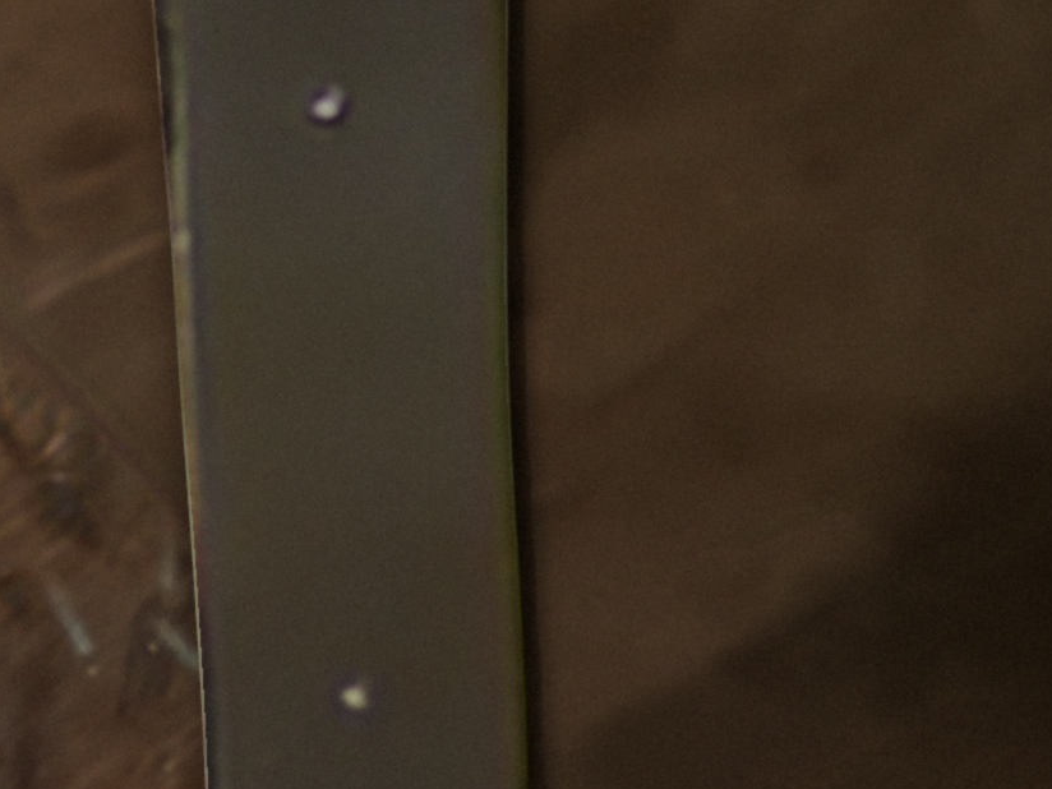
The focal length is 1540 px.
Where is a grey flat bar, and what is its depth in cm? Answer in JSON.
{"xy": [294, 120], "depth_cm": 22.3}
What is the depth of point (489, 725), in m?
0.227
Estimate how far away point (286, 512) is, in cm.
22.5
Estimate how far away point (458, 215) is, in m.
0.223
